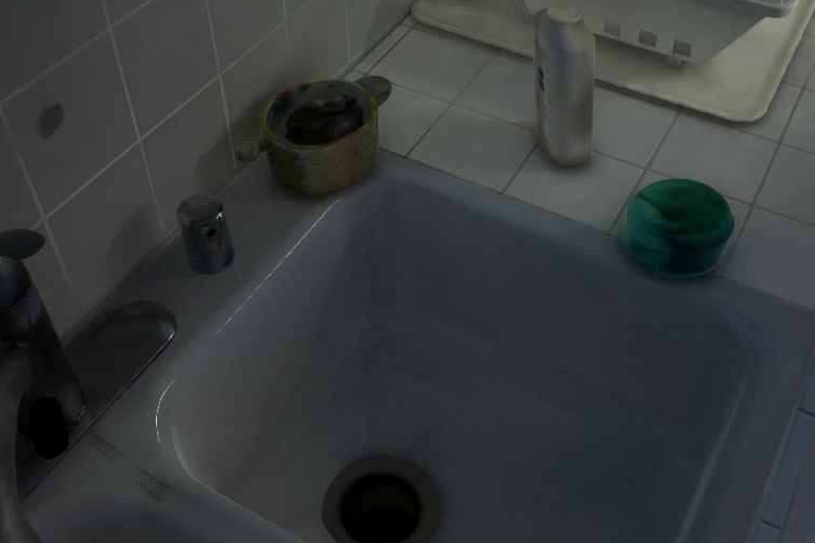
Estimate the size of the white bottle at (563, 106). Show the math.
True size ≈ 16.4 cm
Opposite edges: (563, 4), (563, 168)
Size in the image = 168 - 4 = 164 px
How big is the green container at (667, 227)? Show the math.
True size ≈ 9.3 cm
Opposite edges: (624, 219), (730, 236)
Size in the image = sqrt((730 - 624)^2 + (236 - 219)^2) = 107 px
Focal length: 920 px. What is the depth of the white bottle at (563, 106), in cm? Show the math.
Depth = focal length * true size / size in the image = 920 * 16.4 / 164 = 92.0 cm
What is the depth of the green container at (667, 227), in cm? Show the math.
Depth = focal length * true size / size in the image = 920 * 9.3 / 107 = 80.0 cm
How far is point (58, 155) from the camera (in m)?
0.703
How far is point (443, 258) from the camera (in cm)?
96.6
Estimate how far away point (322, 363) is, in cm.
98.9
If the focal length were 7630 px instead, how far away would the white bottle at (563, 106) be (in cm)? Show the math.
Depth = focal length * true size / size in the image = 7630 * 16.4 / 164 = 763.0 cm
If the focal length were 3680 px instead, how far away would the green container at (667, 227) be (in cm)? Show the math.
Depth = focal length * true size / size in the image = 3680 * 9.3 / 107 = 319.9 cm
